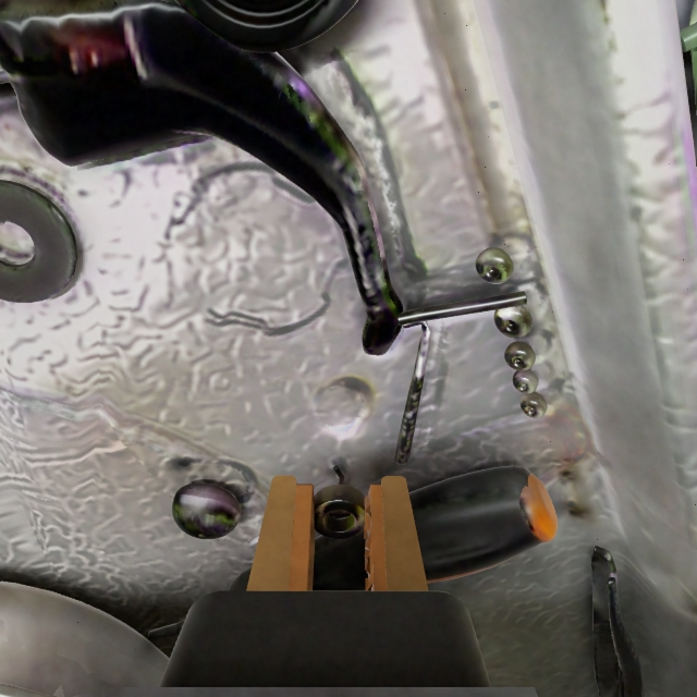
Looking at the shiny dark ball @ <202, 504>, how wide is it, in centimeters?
1.5
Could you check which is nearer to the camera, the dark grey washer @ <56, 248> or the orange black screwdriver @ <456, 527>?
dark grey washer
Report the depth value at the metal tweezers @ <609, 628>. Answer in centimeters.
20.1
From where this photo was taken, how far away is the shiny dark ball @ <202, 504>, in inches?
6.6
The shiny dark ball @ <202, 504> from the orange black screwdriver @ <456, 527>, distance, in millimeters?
55
